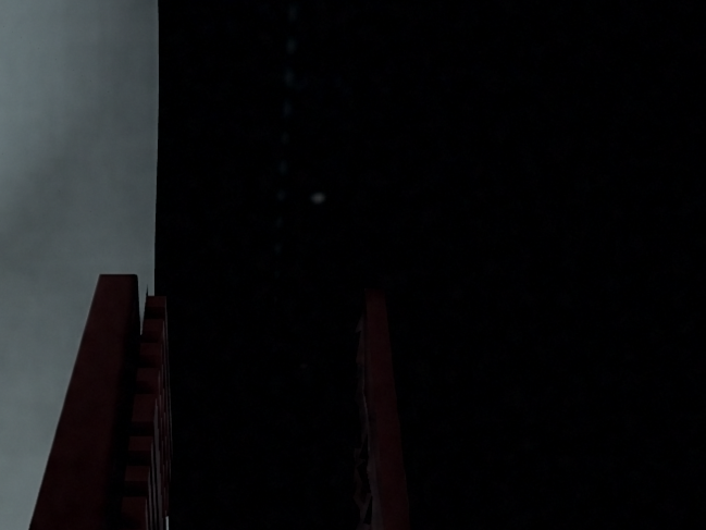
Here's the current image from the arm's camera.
If you measured from the camera, would point x=560, y=41 or point x=237, y=459 be closer? Reply in plain English.
Measured from the camera, the closer of point x=560, y=41 and point x=237, y=459 is point x=560, y=41.
Estimate the distance between the camera and point x=396, y=105. Reply in plain English.
The camera's distance to point x=396, y=105 comes out to 0.147 m.
Using depth, how far is point x=560, y=41 from point x=319, y=198? Reply in plain English.
As the crow flies, point x=560, y=41 to point x=319, y=198 is 0.027 m.
What distance is point x=319, y=198 from the camera at? Reply in plain English.
From where the picture was taken, point x=319, y=198 is about 0.152 m away.
what is distance of point x=362, y=288 to the camera
Reply in plain English.
As far as I can tell, point x=362, y=288 is 0.159 m from the camera.
Let me know the depth of point x=532, y=414. Reply in plain English.
Point x=532, y=414 appears at a camera distance of 0.168 m.
What's the z-distance of point x=171, y=491 from the camera? Reply in plain English.
Looking through the camera, point x=171, y=491 is about 0.173 m away.
Judging from the image, how far is point x=237, y=459 from point x=532, y=414? Reply in plain English.
The estimated distance from point x=532, y=414 to point x=237, y=459 is 0.032 m.
